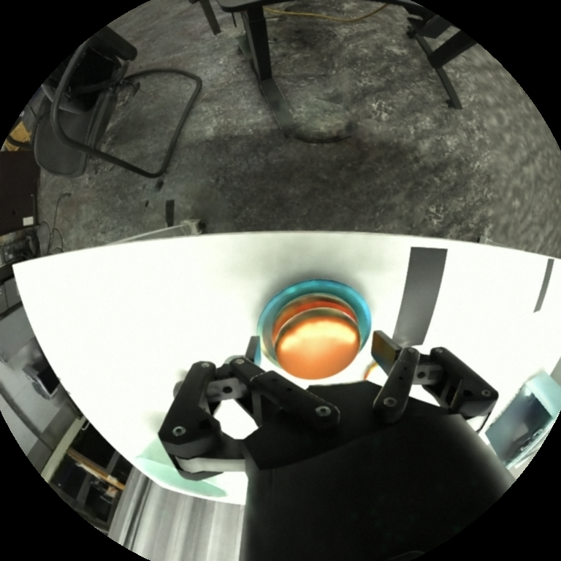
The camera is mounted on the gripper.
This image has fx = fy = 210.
I'd like the distance from the camera to the orange-brown disc at <316, 337>. Measure in centimetres.
Answer: 14.0 cm.
Camera-to-black chair at <80, 147> range (centimetres)?
Answer: 31.5 cm.
From the black chair at <80, 147>, how far is the orange-brown disc at <316, 337> (centimetres)?
Answer: 72.6 cm.
Does the spot at <476, 256> appear deeper in the image than the spot at <163, 429>? (Y/N)
Answer: Y.
What's the depth of the spot at <180, 382> in this frame (centimetres)?
Answer: 19.0 cm.
